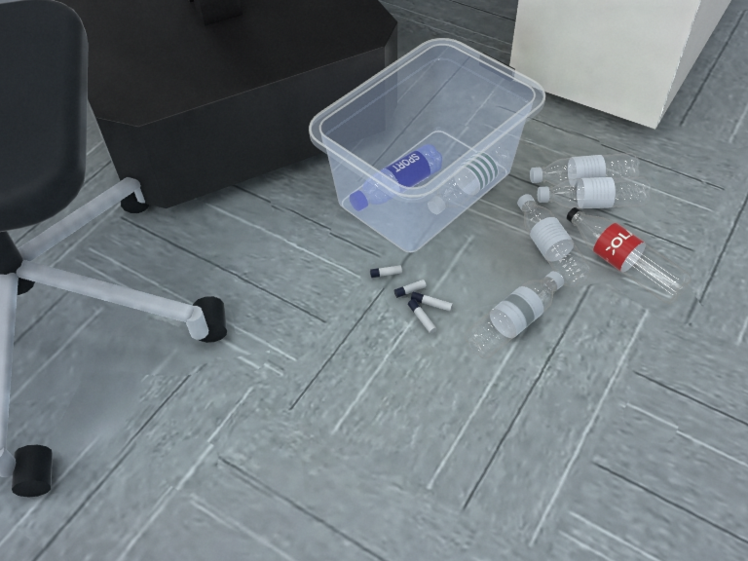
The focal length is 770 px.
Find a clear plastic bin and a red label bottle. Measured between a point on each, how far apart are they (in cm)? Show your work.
Clear plastic bin: pixel (418, 107), depth ≈ 159.0 cm
Red label bottle: pixel (627, 249), depth ≈ 137.5 cm
Difference across the image ≈ 46.7 cm
Depth difference = 159.0 - 137.5 = 21.5 cm
Distance = √(difference across the image² + depth difference²) = √(46.7² + 21.5²) = 51.4 cm
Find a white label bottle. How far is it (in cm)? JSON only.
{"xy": [562, 257], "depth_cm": 138.0}
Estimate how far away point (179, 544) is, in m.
1.139
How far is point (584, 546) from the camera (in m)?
1.117
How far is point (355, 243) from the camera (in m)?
1.487
